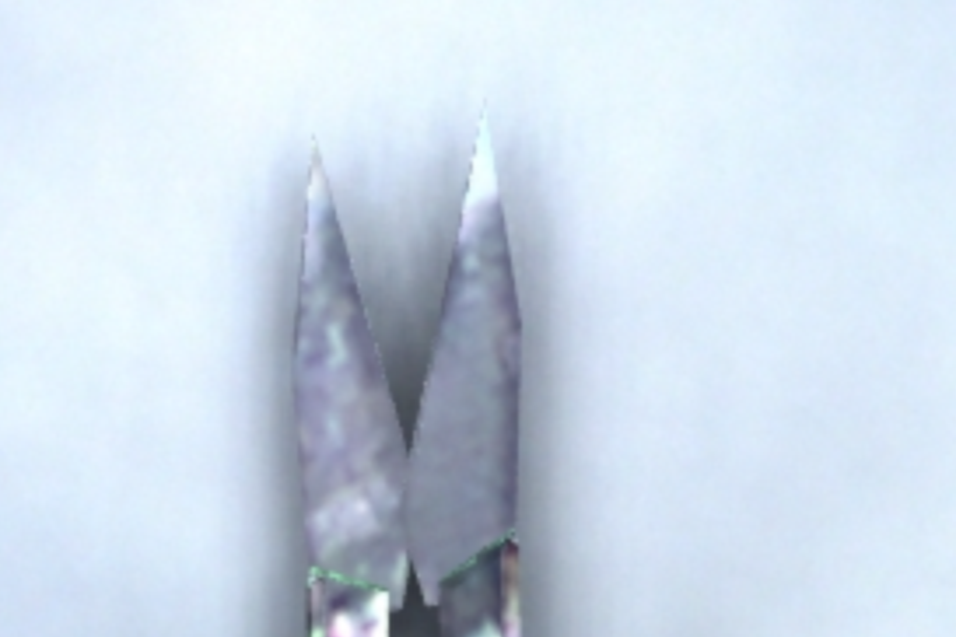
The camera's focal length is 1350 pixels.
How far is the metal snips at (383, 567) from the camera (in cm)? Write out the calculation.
Actual span ~ 1.9 cm
Edges: (309, 567), (518, 567)
Apparent span = 518 - 309 = 209 px
Depth = focal length * actual span / apparent span = 1350 * 1.9 / 209 = 12.3 cm
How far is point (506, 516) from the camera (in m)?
0.12
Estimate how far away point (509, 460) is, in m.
0.12
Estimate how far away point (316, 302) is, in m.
0.12
